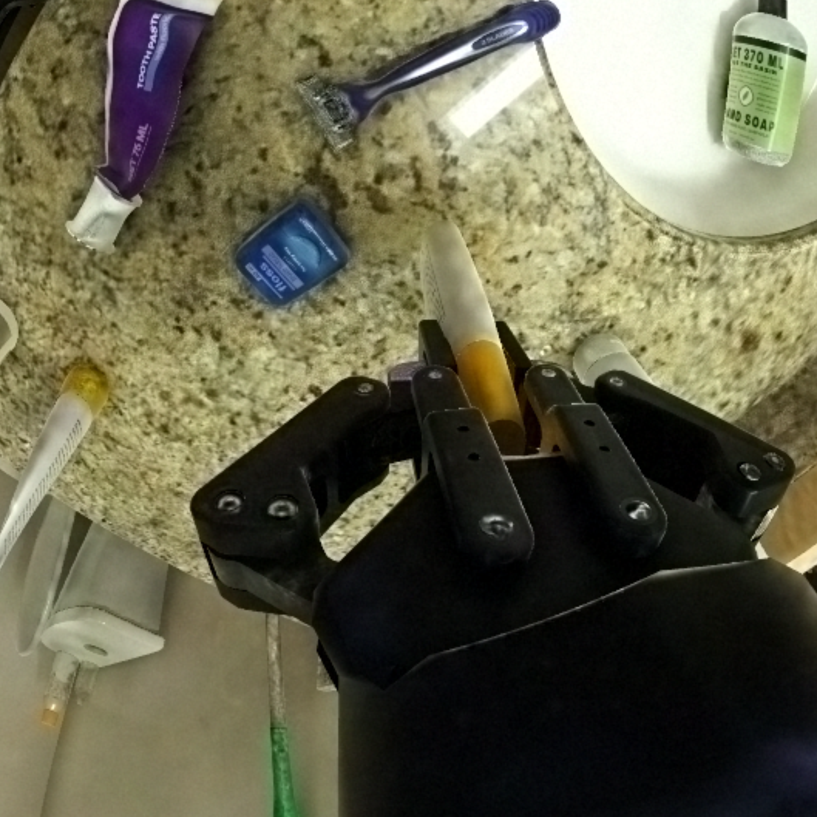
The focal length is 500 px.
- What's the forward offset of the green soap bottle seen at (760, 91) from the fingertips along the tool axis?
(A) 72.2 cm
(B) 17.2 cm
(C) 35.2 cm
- B
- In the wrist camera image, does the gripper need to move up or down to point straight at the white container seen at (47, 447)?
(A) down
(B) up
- A
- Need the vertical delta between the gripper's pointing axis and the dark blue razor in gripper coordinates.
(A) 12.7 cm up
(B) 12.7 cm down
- A
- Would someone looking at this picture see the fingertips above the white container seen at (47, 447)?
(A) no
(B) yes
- B
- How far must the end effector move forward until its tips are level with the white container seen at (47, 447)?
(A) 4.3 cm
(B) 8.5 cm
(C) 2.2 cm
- A
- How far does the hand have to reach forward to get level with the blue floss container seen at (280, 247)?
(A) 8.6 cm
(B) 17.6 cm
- A
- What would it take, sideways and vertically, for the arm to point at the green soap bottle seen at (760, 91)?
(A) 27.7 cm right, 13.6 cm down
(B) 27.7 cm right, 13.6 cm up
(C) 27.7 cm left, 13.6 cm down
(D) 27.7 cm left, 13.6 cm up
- B
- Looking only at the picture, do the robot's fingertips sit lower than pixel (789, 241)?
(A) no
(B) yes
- B
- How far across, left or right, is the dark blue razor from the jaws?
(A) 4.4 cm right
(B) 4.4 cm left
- A
